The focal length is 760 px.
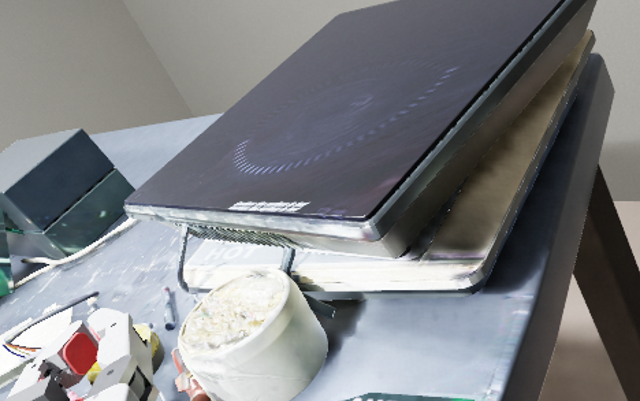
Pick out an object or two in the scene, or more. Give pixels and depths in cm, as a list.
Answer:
- cream cylinder [259, 314]: 54.4 cm
- black induction cooktop [302, 166]: 55.5 cm

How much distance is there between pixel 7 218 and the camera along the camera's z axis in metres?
0.970

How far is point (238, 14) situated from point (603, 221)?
1801 mm

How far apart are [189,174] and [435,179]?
0.771ft

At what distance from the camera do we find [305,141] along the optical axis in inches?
23.30

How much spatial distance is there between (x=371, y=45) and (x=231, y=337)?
31.6cm

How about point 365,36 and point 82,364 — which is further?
point 365,36

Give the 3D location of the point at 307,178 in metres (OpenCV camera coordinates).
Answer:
(-0.010, -0.015, 0.535)

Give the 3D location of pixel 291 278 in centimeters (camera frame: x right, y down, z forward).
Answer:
(-2.3, 6.1, 59.2)

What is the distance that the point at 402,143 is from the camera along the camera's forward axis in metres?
0.513

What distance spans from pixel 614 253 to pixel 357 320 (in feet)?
1.099

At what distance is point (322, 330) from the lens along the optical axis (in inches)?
22.66

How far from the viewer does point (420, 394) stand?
1.613ft

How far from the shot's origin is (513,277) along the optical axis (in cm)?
54.7

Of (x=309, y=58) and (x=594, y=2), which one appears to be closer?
(x=594, y=2)

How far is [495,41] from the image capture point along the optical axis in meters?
0.584

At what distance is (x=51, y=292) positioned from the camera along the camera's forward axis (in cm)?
91.7

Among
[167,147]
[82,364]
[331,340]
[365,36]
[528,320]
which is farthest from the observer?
[167,147]
